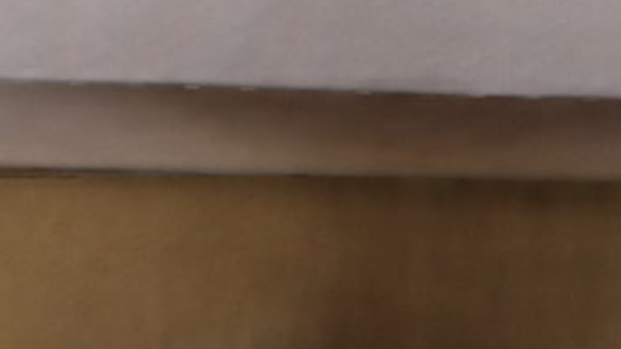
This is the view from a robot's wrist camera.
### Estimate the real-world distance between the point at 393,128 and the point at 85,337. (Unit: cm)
Roughly 10.3 centimetres.

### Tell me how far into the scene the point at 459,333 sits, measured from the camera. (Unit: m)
0.160 metres, roughly.

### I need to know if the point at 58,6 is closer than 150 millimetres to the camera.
yes

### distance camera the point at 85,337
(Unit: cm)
17.0 centimetres.

